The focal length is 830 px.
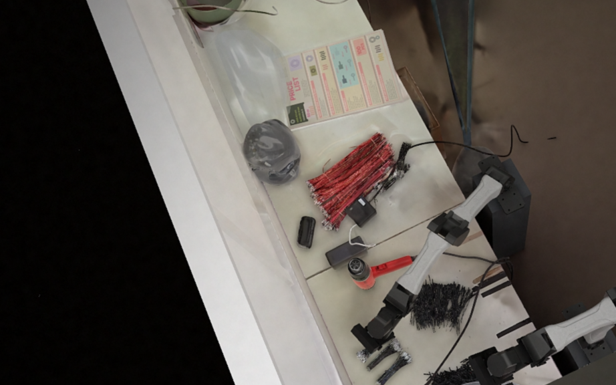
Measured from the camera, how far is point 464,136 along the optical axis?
3.188 meters

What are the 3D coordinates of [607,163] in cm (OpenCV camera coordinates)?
(122.8, -11.9, 339.6)

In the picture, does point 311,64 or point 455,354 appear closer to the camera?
point 455,354

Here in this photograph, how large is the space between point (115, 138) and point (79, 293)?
74.9 cm

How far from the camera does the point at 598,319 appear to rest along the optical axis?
207.6cm

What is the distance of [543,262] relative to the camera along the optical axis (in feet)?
10.932

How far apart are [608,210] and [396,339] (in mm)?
1242

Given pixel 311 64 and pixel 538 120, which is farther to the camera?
pixel 538 120

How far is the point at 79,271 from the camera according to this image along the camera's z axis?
3.754m

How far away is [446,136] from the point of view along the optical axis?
140.83 inches

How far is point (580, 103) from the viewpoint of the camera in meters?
3.496

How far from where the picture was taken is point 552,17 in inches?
143.23

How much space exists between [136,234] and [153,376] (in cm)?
63.9

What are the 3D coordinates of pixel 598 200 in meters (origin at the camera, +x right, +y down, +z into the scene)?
(1.179, 0.031, 3.359)

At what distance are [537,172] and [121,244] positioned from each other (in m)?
1.850

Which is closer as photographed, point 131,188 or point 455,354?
point 455,354

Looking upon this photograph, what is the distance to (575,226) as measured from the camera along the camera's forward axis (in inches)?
131.80
